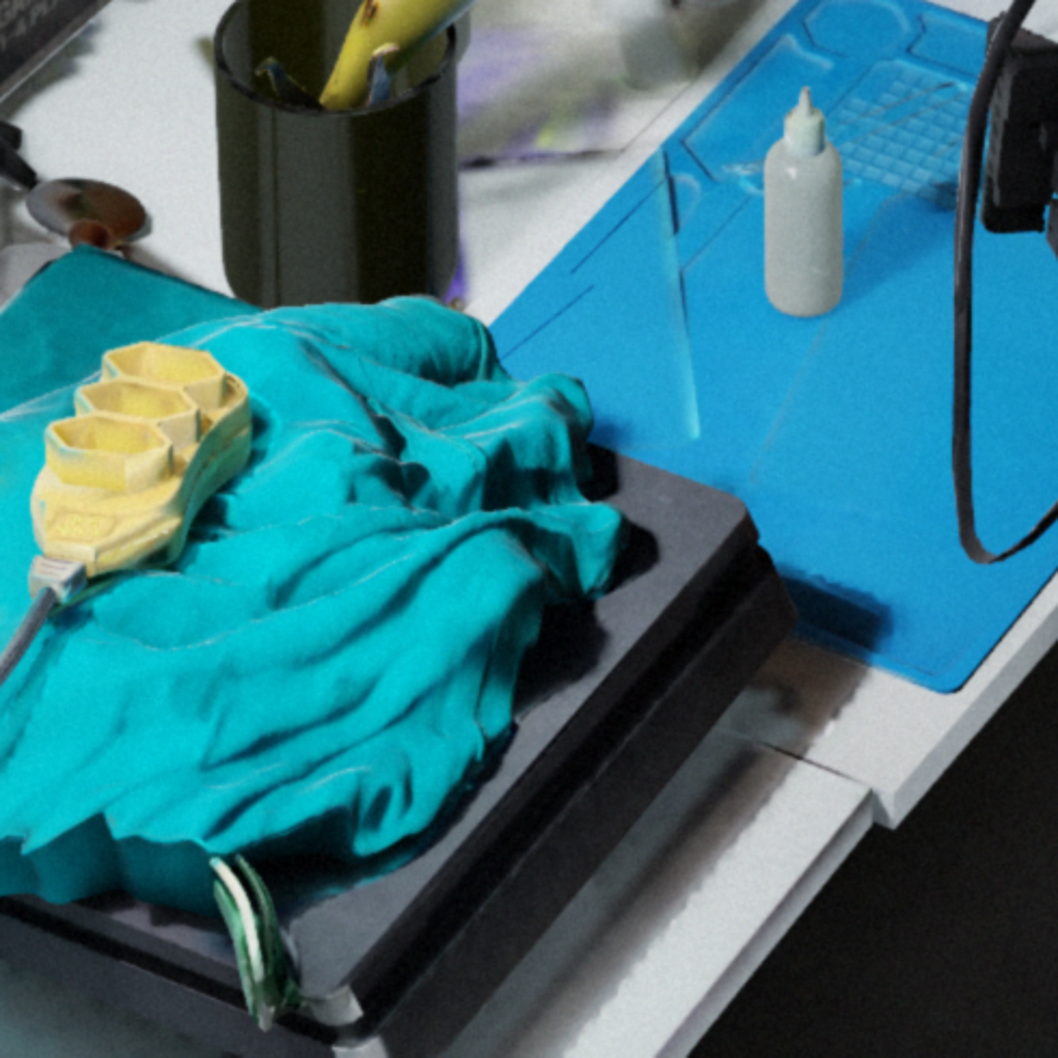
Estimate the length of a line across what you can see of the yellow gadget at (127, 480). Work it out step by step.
Real size ≈ 5.3 cm
Endpoints: (50, 424), (189, 525)
Apparent size = sqrt((189 - 50)^2 + (525 - 424)^2) = 172 px
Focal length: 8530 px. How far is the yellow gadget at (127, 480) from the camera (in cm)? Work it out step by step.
Depth = focal length * real size / apparent size = 8530 * 5.3 / 172 = 262.8 cm
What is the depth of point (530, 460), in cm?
270.3
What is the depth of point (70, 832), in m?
2.56
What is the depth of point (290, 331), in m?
2.71
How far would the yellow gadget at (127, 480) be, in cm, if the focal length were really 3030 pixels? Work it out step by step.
Depth = focal length * real size / apparent size = 3030 * 5.3 / 172 = 93.4 cm
